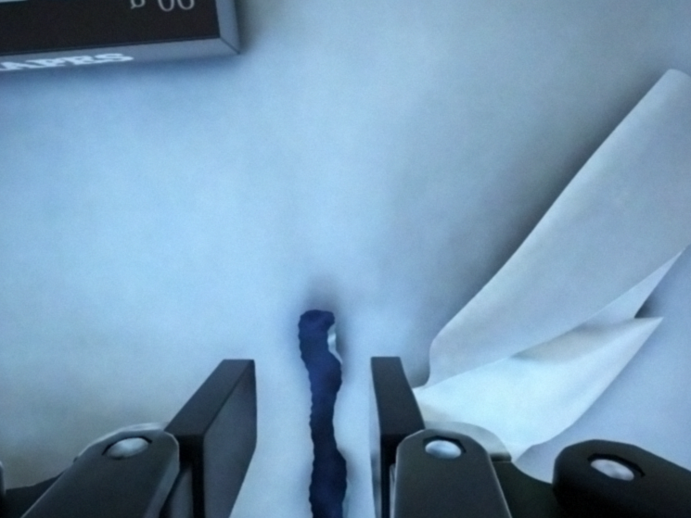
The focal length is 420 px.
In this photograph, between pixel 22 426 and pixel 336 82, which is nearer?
pixel 336 82

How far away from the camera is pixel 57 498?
0.145 feet

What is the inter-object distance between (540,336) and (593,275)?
0.018 m

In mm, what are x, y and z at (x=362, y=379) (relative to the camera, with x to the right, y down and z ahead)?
(6, 41, 145)

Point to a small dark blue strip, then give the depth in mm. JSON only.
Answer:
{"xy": [324, 487], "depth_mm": 150}

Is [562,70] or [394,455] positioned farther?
[562,70]

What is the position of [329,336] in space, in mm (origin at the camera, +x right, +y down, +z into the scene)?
(-5, 25, 133)

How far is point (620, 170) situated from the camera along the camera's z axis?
0.092 m

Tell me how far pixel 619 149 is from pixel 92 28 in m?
0.124

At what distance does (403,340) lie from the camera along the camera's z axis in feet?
0.464

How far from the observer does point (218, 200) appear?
5.13 inches

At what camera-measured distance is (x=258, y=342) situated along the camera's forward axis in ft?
0.467

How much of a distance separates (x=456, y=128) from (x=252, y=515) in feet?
0.513

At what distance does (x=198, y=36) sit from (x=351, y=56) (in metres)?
0.042

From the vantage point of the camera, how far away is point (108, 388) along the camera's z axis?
14.8cm

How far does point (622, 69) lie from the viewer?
0.390ft

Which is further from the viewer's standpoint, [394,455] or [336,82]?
[336,82]

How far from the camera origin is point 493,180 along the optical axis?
127 mm
